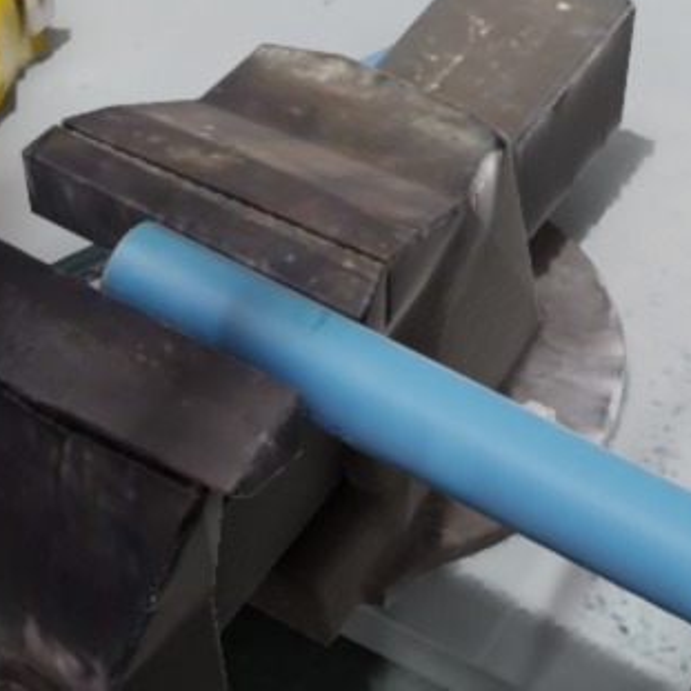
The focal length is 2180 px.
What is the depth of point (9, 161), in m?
0.61
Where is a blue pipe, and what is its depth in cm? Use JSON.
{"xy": [583, 514], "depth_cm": 37.9}
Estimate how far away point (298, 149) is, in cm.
46.2
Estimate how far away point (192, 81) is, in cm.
62.5
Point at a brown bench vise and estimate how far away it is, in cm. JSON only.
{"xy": [298, 118], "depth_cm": 47.6}
